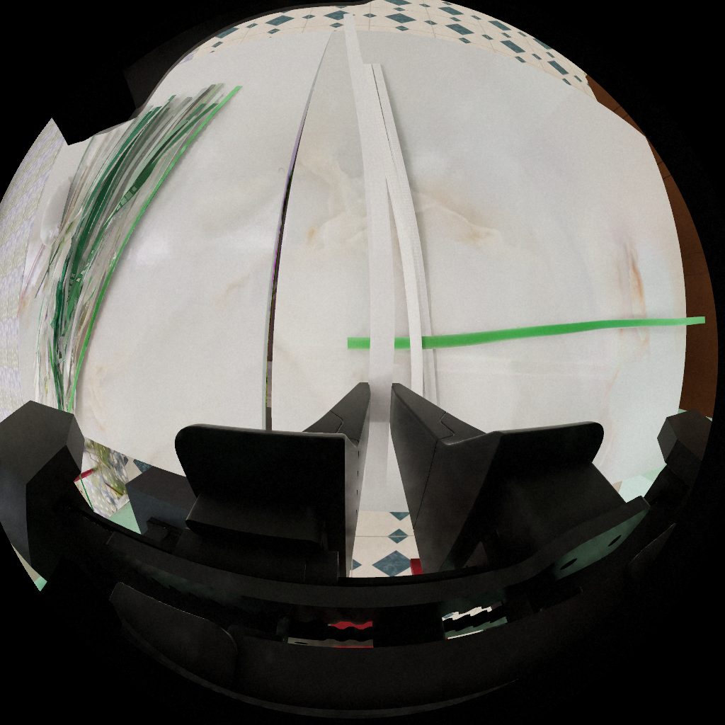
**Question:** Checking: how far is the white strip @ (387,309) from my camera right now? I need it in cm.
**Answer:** 10.2

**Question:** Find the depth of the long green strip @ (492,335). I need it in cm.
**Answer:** 21.2

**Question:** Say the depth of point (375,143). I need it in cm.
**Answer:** 10.0

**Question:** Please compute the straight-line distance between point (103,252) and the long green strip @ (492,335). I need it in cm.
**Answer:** 41.9

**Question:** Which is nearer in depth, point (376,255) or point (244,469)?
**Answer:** point (244,469)

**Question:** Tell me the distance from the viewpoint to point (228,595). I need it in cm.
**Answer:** 2.3

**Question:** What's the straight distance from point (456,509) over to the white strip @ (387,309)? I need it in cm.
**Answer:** 7.4

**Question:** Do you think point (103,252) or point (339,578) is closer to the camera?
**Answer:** point (339,578)

